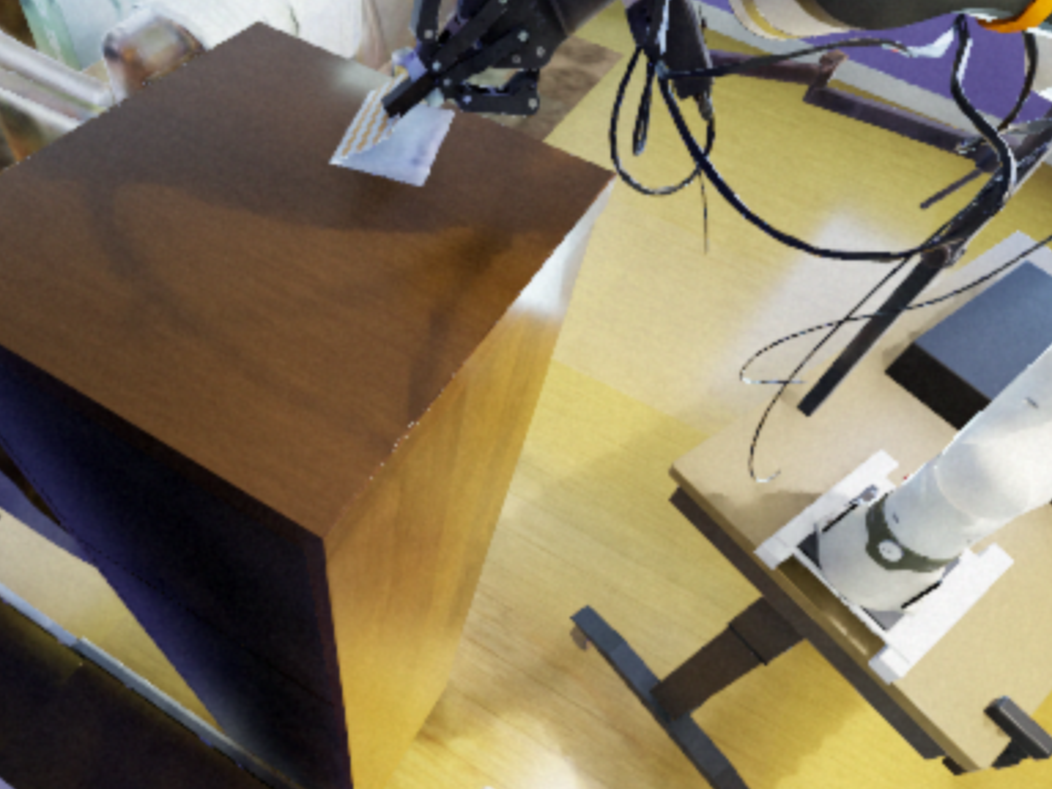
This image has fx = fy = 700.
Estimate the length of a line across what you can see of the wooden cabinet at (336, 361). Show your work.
True size ≈ 61.2 cm
Edge pixels: (87, 556), (593, 162)
Apparent size = √((593 - 87)² + (556 - 162)²) = 641 px
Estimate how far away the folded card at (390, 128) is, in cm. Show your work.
True size ≈ 6.7 cm
Edge pixels: (357, 112), (435, 151)
Apparent size = √((435 - 357)² + (151 - 112)²) = 87 px
Distance from the camera = focal length × true size / apparent size = 700 × 6.7 / 87 = 53.9 cm
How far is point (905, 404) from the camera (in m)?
1.339
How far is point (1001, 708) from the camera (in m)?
0.999
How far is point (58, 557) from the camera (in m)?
1.913
